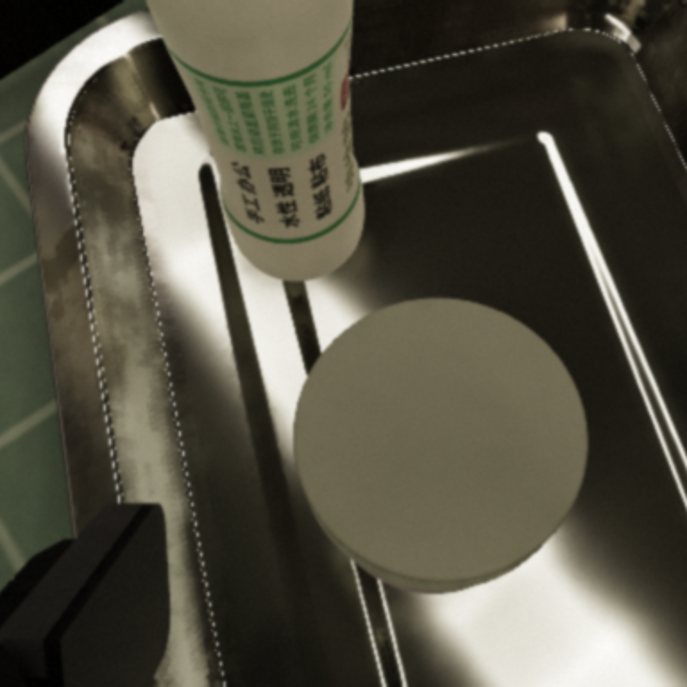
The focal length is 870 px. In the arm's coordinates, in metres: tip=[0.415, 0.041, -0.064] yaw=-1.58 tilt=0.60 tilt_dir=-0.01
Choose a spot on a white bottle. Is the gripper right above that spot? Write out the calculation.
White bottle: at (274, 201)
Where the gripper would land: (433, 581)
Offset right in the picture: about -0.032 m
Offset up in the picture: about 0.079 m
Picture right, in the arm's axes = (cos(yaw), sin(yaw)) = (cos(-1.58), sin(-1.58)) = (-0.009, -1.000)
Picture up, in the arm's axes = (-sin(yaw), cos(yaw)) = (1.000, -0.009)
Move = offset right * picture right + offset up * picture up = -0.032 * (-0.009, -1.000) + 0.079 * (1.000, -0.009) = (0.079, 0.031) m
New position = tip + move = (0.415, 0.041) + (0.079, 0.031) = (0.494, 0.072) m
Distance to move = sqrt(0.079^2 + 0.031^2) = 0.085 m
Lined up (within 0.02 m)? 0.085 >= 0.02, so no
